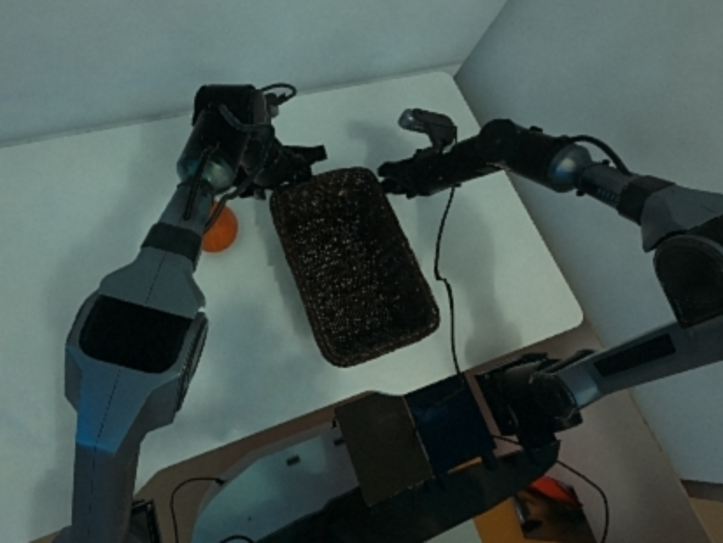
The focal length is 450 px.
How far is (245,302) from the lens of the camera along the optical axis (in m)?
0.744

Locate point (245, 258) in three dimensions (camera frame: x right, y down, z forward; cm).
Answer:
(-20.6, -2.8, 76.5)

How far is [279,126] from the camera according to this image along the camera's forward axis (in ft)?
2.821

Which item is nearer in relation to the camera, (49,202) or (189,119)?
(49,202)

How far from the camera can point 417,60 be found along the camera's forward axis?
0.969m

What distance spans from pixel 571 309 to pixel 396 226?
39.6 centimetres

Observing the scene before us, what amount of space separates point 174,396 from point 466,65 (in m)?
0.988

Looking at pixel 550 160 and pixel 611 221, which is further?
pixel 611 221

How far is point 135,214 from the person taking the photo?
72.8cm

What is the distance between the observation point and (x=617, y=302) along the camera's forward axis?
92.1 cm

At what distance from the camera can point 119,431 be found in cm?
32.6

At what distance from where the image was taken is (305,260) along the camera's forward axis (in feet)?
2.550

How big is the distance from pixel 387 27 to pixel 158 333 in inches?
28.93

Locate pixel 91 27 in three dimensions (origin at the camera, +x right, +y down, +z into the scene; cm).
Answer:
(-38.7, -34.9, 56.2)

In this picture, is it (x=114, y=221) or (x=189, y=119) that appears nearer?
(x=114, y=221)

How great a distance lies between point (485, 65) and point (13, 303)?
3.332 feet

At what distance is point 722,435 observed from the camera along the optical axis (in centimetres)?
84.0

